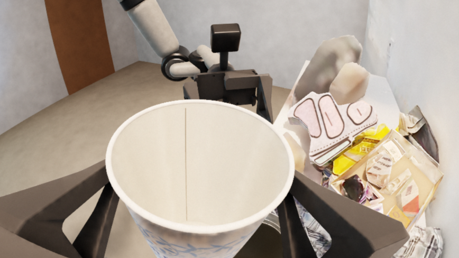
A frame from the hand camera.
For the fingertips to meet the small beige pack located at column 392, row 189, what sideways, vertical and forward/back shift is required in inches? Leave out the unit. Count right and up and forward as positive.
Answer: [+14.9, -7.9, +4.6]
